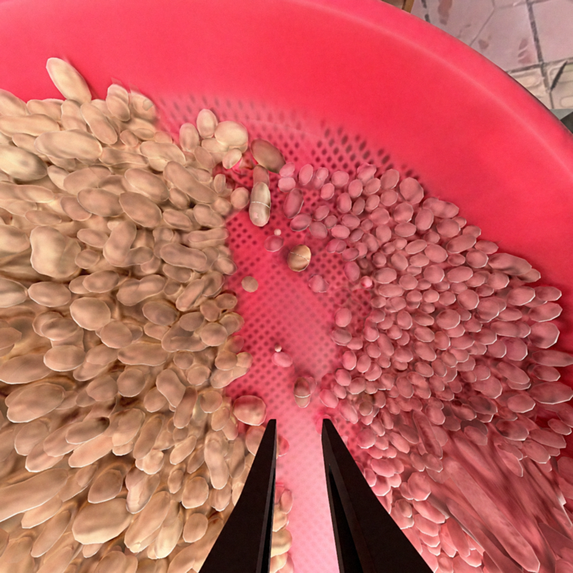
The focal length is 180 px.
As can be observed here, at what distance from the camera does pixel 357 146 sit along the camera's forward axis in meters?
0.130

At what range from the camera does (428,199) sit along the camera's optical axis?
4.82 inches

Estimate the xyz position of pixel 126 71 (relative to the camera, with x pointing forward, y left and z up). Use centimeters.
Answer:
(11.4, 10.0, 13.4)

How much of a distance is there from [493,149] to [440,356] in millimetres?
126

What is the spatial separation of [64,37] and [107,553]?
276mm

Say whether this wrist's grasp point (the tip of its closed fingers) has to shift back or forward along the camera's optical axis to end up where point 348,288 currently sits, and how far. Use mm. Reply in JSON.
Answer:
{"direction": "forward", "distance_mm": 52}

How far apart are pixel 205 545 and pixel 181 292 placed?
147 millimetres

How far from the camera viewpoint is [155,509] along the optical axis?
0.319ft

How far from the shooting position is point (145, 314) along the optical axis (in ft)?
0.338

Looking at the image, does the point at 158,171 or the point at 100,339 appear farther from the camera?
the point at 158,171

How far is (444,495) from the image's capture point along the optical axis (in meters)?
0.106

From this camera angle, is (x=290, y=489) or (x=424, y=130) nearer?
(x=424, y=130)

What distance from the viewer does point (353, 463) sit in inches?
2.41

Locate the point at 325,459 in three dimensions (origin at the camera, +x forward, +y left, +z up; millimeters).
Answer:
(78, -17, -75)

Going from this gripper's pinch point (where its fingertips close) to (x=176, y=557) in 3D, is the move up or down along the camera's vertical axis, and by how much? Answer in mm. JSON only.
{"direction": "down", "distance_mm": 81}

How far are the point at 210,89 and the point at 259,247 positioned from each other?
109 mm

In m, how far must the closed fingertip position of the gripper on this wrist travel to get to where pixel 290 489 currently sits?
0.098

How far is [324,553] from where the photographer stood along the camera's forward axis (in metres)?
0.136

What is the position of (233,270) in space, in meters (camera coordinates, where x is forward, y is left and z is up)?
(0.133, 0.038, 0.012)

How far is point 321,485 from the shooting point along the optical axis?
13.6 cm

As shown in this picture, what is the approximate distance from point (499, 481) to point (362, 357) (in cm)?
8.8

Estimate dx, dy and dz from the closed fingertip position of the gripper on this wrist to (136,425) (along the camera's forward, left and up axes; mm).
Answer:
(10, 86, -7)

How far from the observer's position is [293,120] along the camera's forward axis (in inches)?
5.16

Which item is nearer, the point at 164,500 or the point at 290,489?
the point at 164,500

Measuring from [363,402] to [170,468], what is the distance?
0.131 m
